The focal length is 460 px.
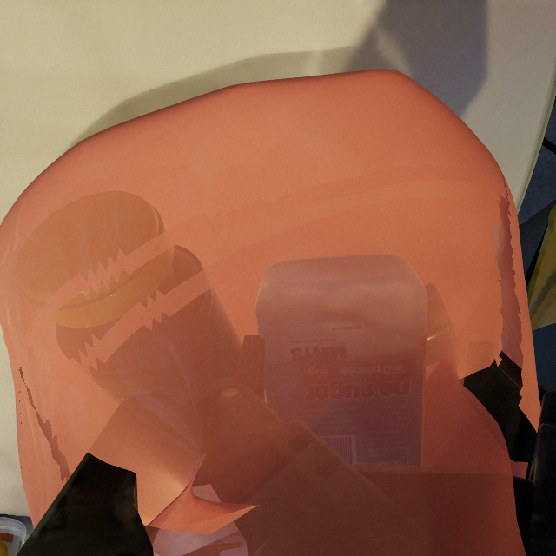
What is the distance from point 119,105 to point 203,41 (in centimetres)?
2.9

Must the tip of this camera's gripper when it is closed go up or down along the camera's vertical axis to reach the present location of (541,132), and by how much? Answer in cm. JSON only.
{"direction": "up", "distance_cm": 7.8}

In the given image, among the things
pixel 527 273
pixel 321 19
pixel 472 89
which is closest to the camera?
pixel 321 19

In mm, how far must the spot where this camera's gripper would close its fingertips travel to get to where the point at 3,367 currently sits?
152

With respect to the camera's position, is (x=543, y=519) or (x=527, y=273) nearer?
(x=543, y=519)

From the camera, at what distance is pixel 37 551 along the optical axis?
2.74 inches

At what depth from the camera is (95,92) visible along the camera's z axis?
4.76 inches

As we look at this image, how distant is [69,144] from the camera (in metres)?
0.130

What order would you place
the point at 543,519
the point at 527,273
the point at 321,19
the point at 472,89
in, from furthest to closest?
1. the point at 527,273
2. the point at 472,89
3. the point at 321,19
4. the point at 543,519

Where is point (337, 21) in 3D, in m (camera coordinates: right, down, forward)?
(0.015, -0.067, 0.119)

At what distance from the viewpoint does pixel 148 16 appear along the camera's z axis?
4.34 inches

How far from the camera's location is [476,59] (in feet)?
0.439

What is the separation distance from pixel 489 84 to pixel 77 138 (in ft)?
0.406

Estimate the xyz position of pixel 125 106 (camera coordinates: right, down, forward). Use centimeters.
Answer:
(-4.2, -4.7, 12.5)

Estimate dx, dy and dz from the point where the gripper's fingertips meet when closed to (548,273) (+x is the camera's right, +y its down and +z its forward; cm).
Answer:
(45.8, -3.7, 65.7)

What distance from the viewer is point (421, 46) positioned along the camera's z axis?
128mm

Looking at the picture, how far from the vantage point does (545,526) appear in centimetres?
7.1

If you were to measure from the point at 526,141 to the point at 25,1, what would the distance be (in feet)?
0.508

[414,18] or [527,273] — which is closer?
[414,18]

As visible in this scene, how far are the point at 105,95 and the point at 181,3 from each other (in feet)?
0.102

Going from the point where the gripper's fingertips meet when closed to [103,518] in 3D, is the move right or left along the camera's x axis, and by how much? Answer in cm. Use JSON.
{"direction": "left", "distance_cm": 6.0}

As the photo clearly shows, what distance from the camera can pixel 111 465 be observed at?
8.8 centimetres

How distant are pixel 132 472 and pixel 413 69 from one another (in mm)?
126

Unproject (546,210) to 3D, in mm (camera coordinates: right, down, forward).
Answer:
(1079, -271, 1841)

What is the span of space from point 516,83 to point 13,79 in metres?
0.144

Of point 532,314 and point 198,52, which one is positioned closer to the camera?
point 198,52

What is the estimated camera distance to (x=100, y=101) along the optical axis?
123 millimetres
